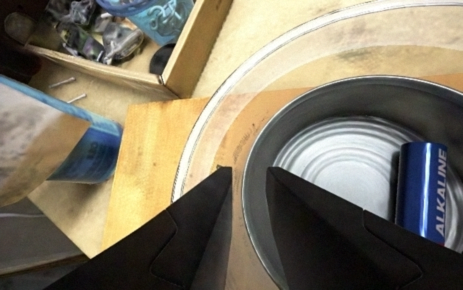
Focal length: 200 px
**Question:** Robot, how far forward along the gripper's axis is the spot at pixel x=455, y=177 from your fingertips?
**Answer:** Approximately 0.9 centimetres

**Question:** Tell me how much farther the gripper must advance to line up with the small grey bag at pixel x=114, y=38.
**Answer:** Approximately 18.0 centimetres

**Question:** Is the small grey bag left or right of the robot hand?
**Answer:** Left

